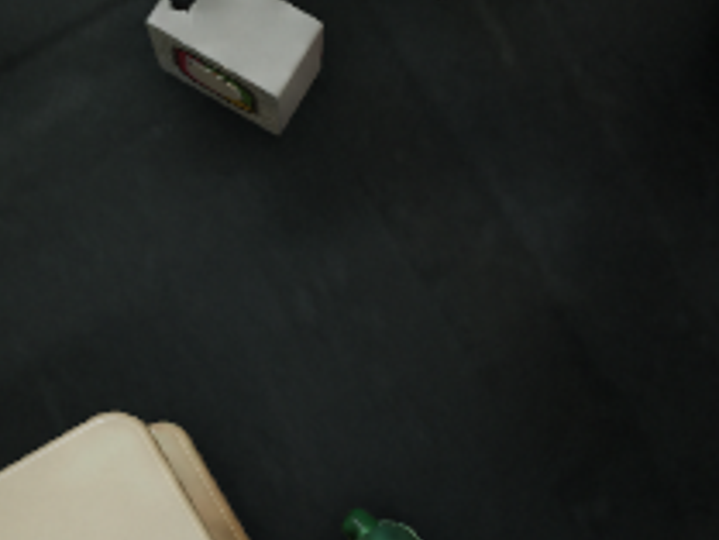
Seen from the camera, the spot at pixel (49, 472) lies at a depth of 22.8 cm.
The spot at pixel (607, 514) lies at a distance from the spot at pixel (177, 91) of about 15.7 cm.
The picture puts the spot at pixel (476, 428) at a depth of 34.3 cm.
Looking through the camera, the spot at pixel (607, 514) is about 34.1 cm away.
